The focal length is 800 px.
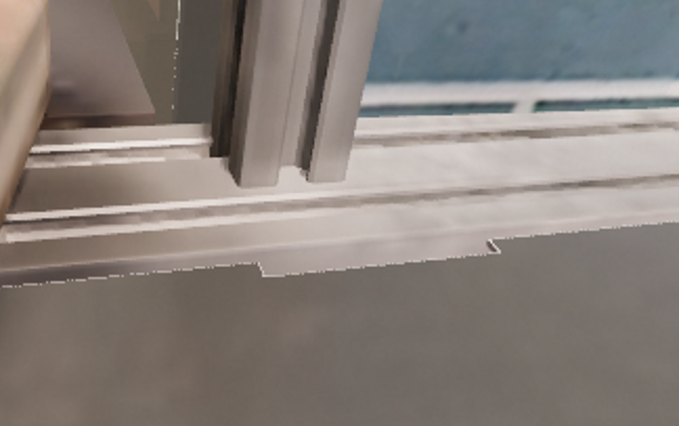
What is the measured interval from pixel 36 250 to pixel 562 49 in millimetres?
170

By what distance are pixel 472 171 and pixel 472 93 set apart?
0.036 metres

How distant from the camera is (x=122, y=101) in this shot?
0.721ft

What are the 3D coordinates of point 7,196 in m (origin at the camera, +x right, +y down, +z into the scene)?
(-0.070, -0.004, 0.163)

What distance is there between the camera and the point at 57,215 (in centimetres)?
17.9

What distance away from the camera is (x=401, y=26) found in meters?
0.230

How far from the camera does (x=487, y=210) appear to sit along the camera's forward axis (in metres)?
0.212

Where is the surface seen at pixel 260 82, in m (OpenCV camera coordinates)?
(-0.019, -0.030, 0.185)

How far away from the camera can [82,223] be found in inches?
7.32

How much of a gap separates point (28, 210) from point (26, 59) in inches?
1.35

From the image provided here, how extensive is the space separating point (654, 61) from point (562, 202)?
80 millimetres

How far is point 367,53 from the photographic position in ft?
0.630

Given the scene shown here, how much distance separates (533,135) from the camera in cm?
26.7

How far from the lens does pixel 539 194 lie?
9.36 inches

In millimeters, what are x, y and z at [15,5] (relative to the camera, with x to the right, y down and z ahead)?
(-75, -48, 179)

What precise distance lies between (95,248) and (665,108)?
0.673 feet

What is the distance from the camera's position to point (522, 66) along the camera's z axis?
254 millimetres
